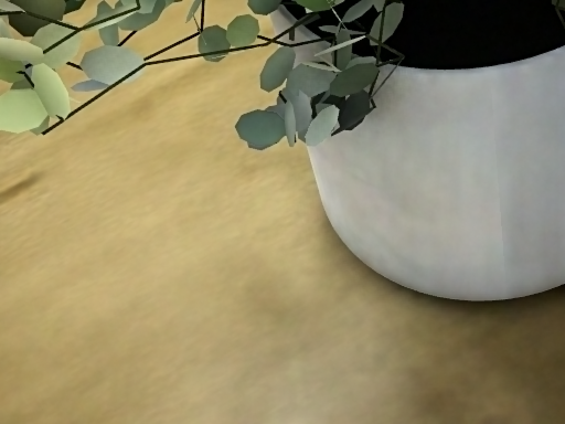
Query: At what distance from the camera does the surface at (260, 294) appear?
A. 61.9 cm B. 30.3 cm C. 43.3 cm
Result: C.
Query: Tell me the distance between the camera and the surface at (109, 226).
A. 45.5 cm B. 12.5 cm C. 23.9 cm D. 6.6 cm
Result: A.
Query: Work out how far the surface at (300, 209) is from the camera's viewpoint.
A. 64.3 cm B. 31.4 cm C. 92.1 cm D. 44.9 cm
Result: D.
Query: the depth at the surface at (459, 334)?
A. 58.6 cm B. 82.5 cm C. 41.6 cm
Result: C.
